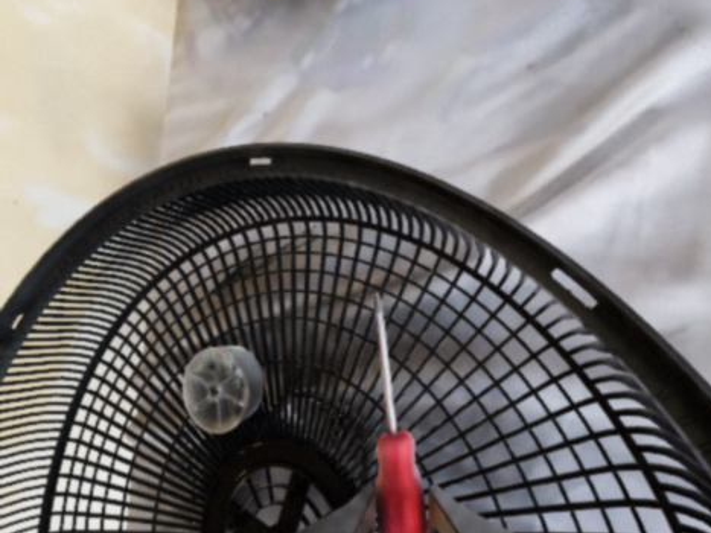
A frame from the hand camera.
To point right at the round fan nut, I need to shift 11.9 centimeters left and 3.2 centimeters up.
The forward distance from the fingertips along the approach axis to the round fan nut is 4.9 centimeters.
